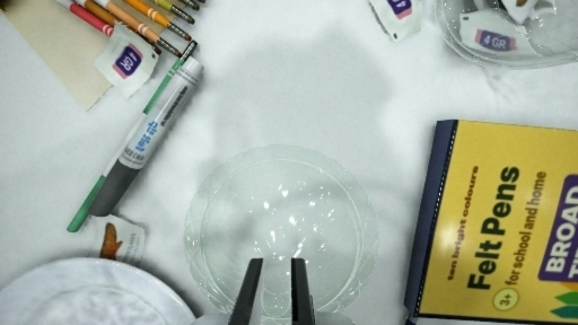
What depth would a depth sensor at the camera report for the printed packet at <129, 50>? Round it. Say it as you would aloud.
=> fifteen centimetres
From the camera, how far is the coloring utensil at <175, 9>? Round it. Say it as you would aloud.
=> fourteen centimetres
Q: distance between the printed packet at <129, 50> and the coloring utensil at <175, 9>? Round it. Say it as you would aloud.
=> four centimetres
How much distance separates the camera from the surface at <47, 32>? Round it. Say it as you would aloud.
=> fifteen centimetres
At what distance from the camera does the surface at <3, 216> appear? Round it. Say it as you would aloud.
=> sixteen centimetres
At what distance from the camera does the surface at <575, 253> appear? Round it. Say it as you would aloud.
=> sixteen centimetres
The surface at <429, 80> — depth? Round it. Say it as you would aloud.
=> sixteen centimetres
